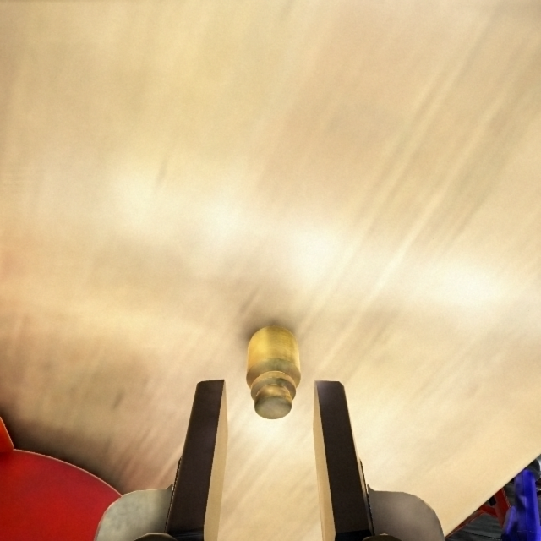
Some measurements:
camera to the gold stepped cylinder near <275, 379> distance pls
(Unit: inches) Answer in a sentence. Measured from the camera, the gold stepped cylinder near <275, 379> is 4.8 in away.
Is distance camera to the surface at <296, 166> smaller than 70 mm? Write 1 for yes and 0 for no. 0
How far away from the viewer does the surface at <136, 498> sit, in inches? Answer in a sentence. The surface at <136, 498> lies at roughly 3.6 in from the camera.
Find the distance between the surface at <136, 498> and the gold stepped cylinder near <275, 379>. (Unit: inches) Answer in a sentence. The straight-line distance between the surface at <136, 498> and the gold stepped cylinder near <275, 379> is 1.6 in.
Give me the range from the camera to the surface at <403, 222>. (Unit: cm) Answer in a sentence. The range from the camera to the surface at <403, 222> is 12.2 cm.
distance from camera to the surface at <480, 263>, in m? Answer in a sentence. The distance from the camera to the surface at <480, 263> is 0.128 m.
